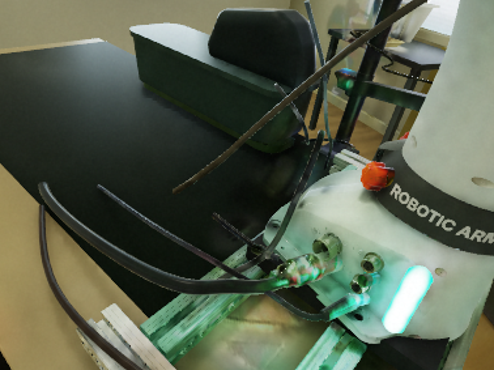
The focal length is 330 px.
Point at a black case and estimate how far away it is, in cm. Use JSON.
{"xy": [262, 41], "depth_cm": 53.6}
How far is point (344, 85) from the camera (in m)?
0.575
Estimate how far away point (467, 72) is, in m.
0.200
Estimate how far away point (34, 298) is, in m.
0.344
